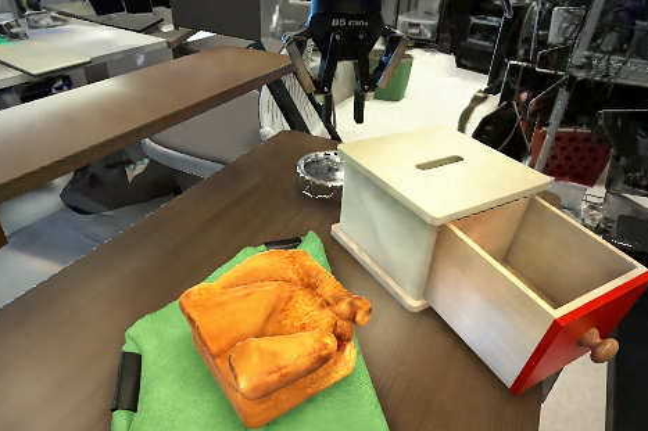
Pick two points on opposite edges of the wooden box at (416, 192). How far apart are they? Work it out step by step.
True size ≈ 17.8 cm
Opposite edges: (353, 256), (471, 138)
Size in pixels = √((471 - 353)² + (256 - 138)²) = 167 px
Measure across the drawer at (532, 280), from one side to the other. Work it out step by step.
True size ≈ 14.6 cm
Opposite edges: (481, 359), (573, 220)
Size in pixels = √((573 - 481)² + (359 - 220)²) = 167 px
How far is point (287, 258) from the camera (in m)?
0.352
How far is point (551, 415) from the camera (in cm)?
115.0
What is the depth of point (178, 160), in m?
1.226
